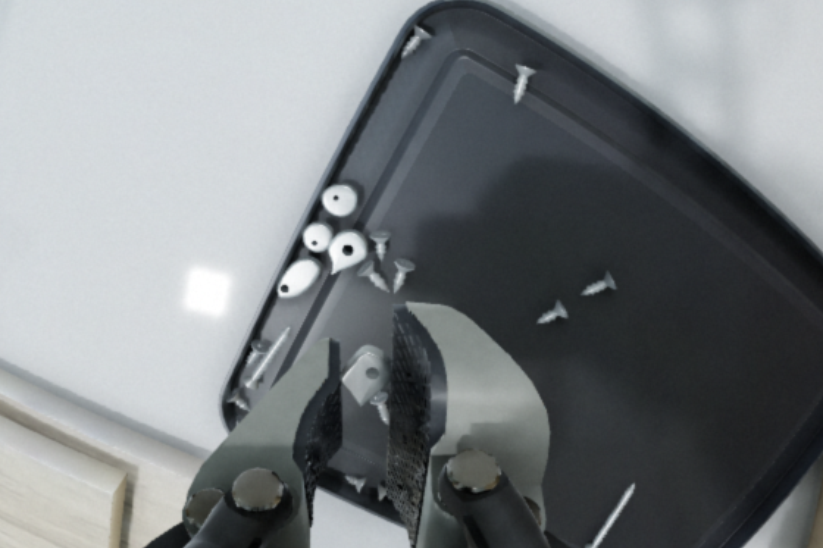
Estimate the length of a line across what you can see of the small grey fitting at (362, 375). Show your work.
Physical size ≈ 1.3 cm
Endpoints: (346, 389), (387, 355)
Size in the image = √((387 - 346)² + (389 - 355)²) = 53 px
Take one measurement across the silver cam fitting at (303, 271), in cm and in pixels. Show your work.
Physical size ≈ 1.7 cm
Endpoints: (279, 296), (317, 258)
Size in the image = √((317 - 279)² + (296 - 258)²) = 54 px
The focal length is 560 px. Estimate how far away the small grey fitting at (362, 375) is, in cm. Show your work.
Distance from the camera = focal length × physical size / size in the image = 560 × 1.3 / 53 = 13.7 cm
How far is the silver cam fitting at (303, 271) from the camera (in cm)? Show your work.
Distance from the camera = focal length × physical size / size in the image = 560 × 1.7 / 54 = 17.6 cm
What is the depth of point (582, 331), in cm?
17.2
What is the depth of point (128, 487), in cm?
20.6
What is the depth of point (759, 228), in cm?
15.6
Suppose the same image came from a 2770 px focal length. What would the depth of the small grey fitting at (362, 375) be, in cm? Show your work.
Distance from the camera = focal length × physical size / size in the image = 2770 × 1.3 / 53 = 67.9 cm
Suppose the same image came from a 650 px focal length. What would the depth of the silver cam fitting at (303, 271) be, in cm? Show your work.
Distance from the camera = focal length × physical size / size in the image = 650 × 1.7 / 54 = 20.5 cm
